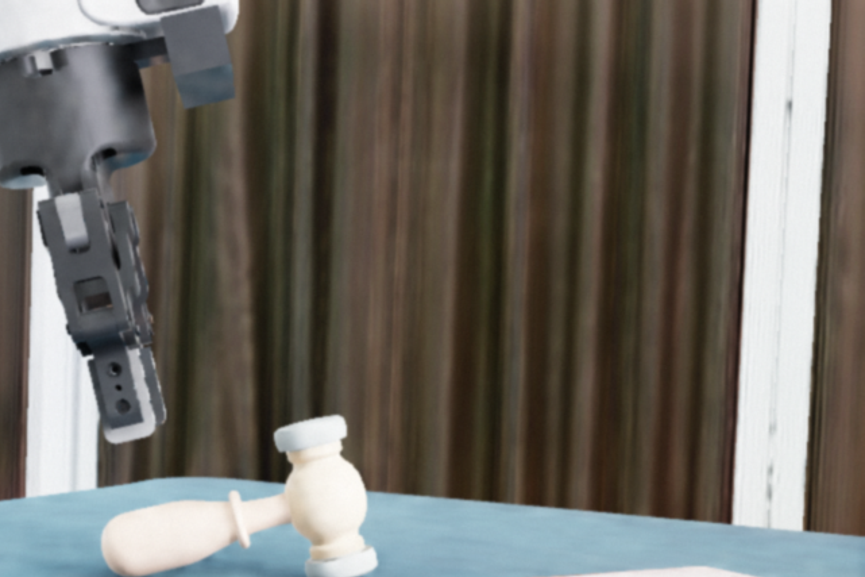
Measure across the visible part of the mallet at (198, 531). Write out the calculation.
Real size ≈ 12.0 cm
Endpoints: (103, 556), (365, 490)
Apparent size = √((365 − 103)² + (556 − 490)²) = 270 px
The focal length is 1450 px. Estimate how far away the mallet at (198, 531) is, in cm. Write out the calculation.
Distance from the camera = focal length × real size ÷ apparent size = 1450 × 12.0 ÷ 270 = 64.4 cm
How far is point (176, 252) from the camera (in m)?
1.125
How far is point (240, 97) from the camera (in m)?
1.110
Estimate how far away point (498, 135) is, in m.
1.071
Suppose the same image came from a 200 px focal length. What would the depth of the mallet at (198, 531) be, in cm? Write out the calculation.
Distance from the camera = focal length × real size ÷ apparent size = 200 × 12.0 ÷ 270 = 8.9 cm
